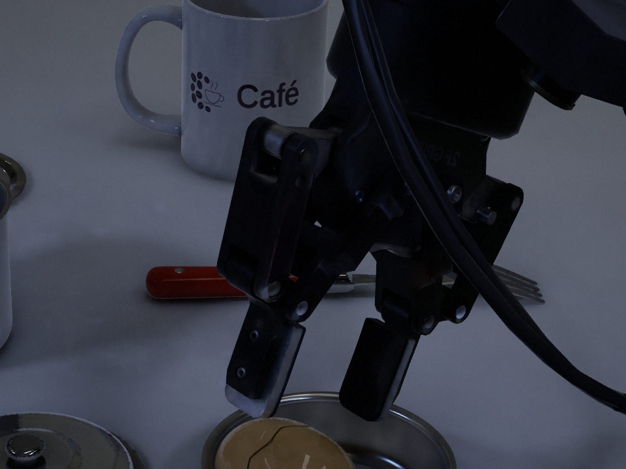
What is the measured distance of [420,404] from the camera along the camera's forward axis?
712 millimetres

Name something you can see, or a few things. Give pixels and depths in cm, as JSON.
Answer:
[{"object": "brown egg", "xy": [237, 453], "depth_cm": 60.7}]

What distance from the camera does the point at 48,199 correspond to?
878mm

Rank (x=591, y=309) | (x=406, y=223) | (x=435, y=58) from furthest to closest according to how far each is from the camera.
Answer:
1. (x=591, y=309)
2. (x=406, y=223)
3. (x=435, y=58)

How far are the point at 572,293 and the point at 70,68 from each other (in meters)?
0.40

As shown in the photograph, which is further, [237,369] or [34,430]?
[34,430]

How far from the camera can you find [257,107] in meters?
0.89

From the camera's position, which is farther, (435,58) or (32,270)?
(32,270)

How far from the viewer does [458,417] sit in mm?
705

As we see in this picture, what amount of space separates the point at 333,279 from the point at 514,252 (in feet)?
0.95

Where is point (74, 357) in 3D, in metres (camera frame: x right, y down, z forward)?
(-0.108, 0.056, 0.735)

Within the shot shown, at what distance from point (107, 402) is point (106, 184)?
0.22 m

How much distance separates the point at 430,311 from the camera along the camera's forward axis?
2.034 feet

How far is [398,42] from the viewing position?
553 mm

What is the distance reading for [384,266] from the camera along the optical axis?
24.49 inches

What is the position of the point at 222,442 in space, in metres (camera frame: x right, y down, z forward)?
(-0.035, 0.080, 0.624)

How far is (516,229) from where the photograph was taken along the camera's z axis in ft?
2.85

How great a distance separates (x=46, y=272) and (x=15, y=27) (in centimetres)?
35.5
